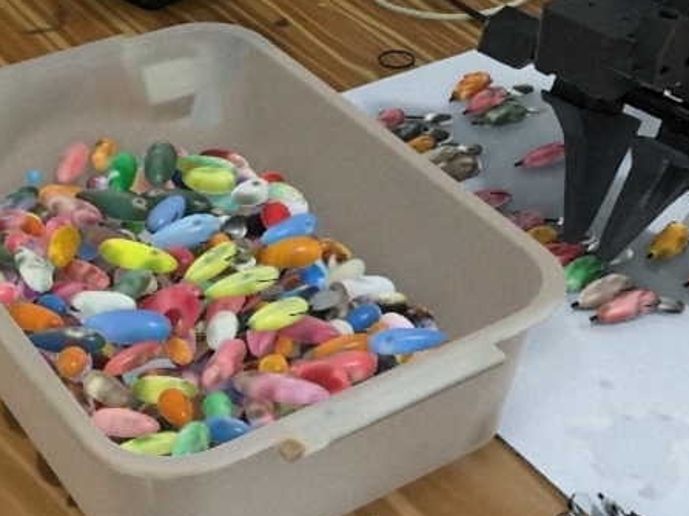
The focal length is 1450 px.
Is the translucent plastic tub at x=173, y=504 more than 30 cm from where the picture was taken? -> Yes
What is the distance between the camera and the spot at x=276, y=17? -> Approximately 100.0 cm
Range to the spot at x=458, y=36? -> Approximately 97.9 cm
